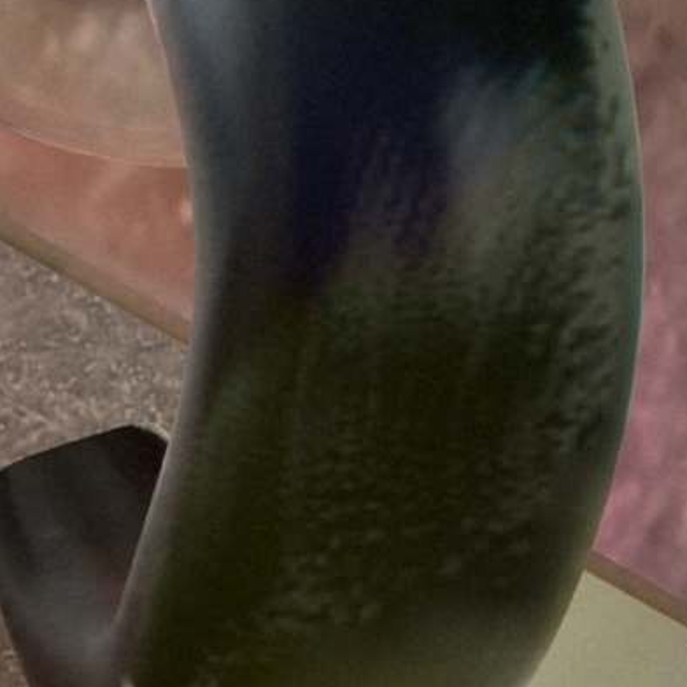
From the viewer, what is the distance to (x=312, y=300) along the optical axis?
0.201ft

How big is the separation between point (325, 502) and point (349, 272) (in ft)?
0.04

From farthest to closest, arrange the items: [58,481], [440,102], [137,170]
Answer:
1. [137,170]
2. [58,481]
3. [440,102]

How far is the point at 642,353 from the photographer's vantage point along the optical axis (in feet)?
0.69

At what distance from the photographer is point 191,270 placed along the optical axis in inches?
7.57

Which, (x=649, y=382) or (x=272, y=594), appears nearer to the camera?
(x=272, y=594)

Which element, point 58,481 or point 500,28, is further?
point 58,481

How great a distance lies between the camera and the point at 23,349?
979mm

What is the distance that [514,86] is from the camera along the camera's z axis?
6.2cm

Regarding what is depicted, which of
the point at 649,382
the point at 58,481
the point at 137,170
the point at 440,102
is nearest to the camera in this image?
the point at 440,102

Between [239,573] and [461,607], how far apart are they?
0.037 feet

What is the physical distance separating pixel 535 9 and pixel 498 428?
19 mm

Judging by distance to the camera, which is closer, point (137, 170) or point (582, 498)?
point (582, 498)

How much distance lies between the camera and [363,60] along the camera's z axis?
0.198ft

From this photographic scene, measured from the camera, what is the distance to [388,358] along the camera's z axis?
62 mm

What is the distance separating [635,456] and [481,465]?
15.1 cm

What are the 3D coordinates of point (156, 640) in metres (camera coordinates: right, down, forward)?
(-0.009, 0.015, 0.070)

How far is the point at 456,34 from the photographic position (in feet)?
0.20

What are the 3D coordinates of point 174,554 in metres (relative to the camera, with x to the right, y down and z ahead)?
(-0.008, 0.010, 0.067)

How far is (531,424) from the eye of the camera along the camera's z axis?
0.213ft

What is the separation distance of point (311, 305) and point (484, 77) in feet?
0.04

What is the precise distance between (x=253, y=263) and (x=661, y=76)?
15.7 cm

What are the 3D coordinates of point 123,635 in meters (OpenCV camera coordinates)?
(-0.012, 0.016, 0.076)
